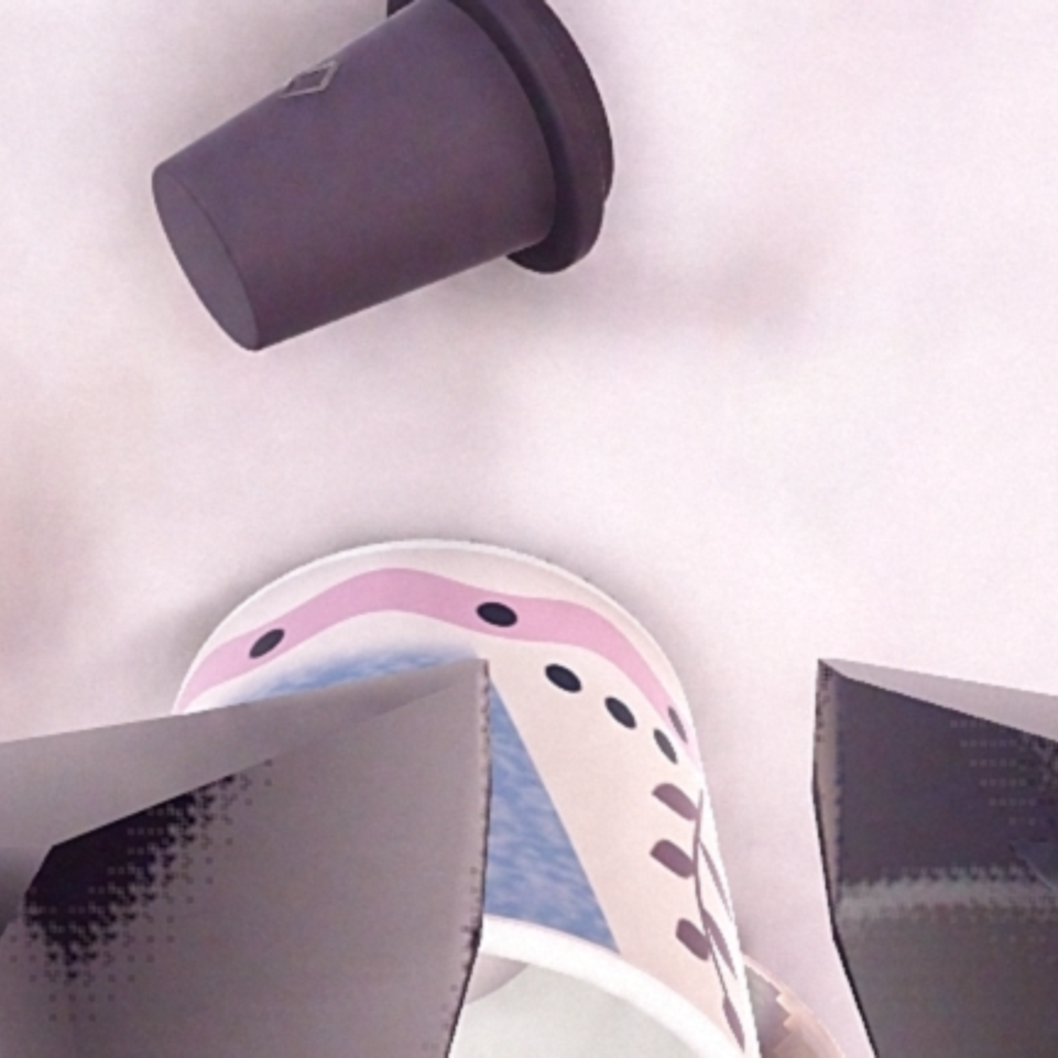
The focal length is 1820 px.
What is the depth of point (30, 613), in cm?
25.4
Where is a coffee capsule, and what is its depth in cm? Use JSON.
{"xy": [422, 160], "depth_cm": 18.6}
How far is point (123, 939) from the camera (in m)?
0.057
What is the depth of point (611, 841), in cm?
20.6
